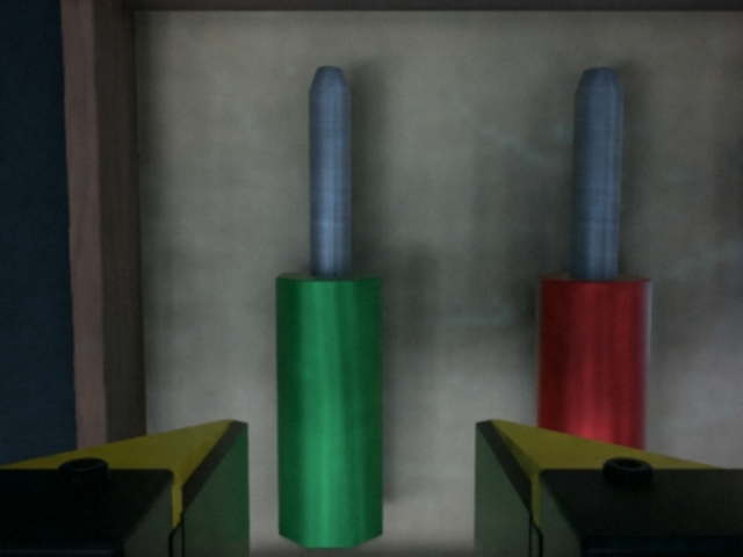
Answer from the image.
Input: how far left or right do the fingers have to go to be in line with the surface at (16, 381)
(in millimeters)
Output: left: 66 millimeters
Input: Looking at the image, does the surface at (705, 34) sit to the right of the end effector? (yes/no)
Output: yes
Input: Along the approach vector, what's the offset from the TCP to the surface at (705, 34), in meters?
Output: 0.043 meters
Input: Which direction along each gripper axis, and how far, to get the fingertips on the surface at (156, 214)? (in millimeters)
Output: left: 37 millimeters, up: 36 millimeters and forward: 44 millimeters
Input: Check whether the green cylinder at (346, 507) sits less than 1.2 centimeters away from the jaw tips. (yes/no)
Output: no
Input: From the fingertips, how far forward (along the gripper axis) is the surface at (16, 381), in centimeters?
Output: 4.8 centimeters
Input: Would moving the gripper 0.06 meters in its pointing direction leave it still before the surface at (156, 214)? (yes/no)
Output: no
